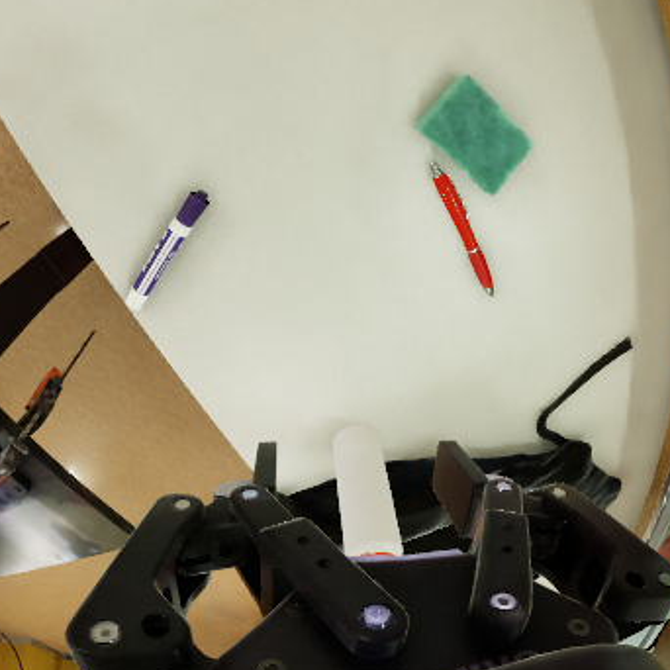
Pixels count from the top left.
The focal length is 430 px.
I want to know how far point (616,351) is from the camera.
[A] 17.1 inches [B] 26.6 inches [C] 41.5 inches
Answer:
A
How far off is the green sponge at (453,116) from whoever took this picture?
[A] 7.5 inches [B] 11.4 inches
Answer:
B
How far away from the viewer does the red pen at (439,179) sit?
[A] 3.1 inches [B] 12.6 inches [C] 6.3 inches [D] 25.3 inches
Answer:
B
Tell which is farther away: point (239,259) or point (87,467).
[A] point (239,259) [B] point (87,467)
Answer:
B
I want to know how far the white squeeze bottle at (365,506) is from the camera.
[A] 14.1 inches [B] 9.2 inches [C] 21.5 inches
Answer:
A
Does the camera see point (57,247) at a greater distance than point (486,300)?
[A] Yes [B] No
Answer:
A
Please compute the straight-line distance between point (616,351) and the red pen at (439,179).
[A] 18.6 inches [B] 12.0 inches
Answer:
B
